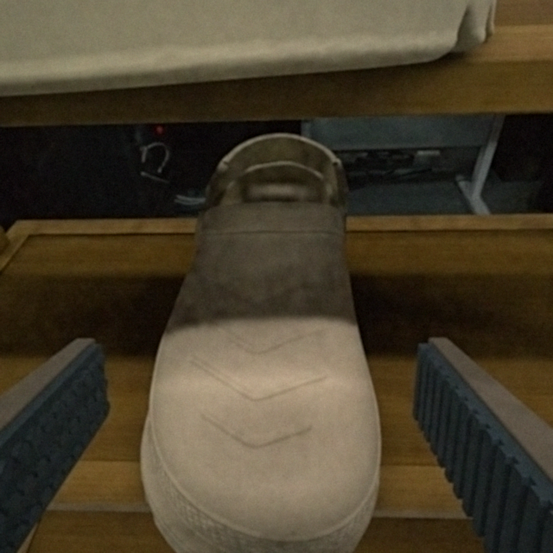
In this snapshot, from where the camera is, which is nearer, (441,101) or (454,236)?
(441,101)

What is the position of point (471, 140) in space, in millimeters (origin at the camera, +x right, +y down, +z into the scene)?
(742, -518, 1652)

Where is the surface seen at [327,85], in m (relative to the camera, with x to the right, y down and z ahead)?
(0.008, -0.031, 0.070)

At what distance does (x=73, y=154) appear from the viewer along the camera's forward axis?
150.9 cm

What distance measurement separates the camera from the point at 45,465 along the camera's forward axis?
2.96 inches

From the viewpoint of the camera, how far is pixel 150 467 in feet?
0.62

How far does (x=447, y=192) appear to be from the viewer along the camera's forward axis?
190.6cm

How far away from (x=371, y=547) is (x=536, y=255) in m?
0.26

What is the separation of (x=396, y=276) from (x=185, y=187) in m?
1.84

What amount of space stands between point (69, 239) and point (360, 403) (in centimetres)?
28.6

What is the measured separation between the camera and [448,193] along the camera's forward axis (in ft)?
6.23

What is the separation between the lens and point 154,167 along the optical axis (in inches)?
72.04

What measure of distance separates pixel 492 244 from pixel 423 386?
0.885 ft

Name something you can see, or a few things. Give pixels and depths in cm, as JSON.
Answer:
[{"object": "beige clog", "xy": [283, 316], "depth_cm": 18.2}]

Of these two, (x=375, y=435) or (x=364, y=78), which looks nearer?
(x=364, y=78)

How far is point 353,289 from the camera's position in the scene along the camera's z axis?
0.30 meters

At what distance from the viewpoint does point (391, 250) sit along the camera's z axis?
12.90 inches

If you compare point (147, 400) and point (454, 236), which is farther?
point (454, 236)
